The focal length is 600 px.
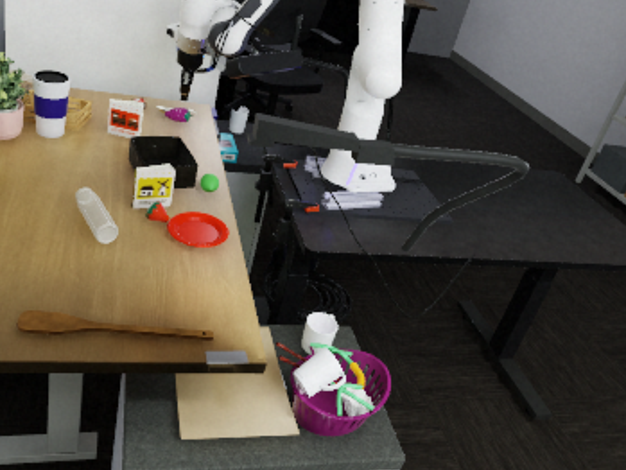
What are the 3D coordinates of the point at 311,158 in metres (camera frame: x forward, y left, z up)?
(1.833, 0.006, 0.239)

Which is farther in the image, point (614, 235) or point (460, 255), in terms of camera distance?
point (614, 235)

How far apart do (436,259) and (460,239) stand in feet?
0.473

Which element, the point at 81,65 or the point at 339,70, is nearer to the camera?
the point at 81,65

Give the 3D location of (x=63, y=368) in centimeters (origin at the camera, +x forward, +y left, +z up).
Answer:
(97.2, 40.6, -21.5)

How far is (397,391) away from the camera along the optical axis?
2195 millimetres

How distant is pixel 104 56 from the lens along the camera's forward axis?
5.959ft

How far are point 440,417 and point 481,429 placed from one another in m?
0.146

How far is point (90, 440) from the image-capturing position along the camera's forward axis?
1701 mm

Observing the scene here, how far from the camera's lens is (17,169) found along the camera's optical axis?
1.387 meters

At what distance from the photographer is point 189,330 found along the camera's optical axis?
3.524 ft

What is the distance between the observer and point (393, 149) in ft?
3.559

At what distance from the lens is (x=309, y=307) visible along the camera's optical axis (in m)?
2.465

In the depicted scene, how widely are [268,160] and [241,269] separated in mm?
596

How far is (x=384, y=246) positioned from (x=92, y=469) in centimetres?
100.6

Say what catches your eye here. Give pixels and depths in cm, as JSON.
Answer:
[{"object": "purple basket", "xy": [325, 406], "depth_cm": 129.7}, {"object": "wooden spatula", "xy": [29, 320], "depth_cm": 100.3}]

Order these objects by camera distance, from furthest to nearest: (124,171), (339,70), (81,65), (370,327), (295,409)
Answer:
1. (370,327)
2. (339,70)
3. (81,65)
4. (124,171)
5. (295,409)

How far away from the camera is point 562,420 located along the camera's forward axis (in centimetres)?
228.2
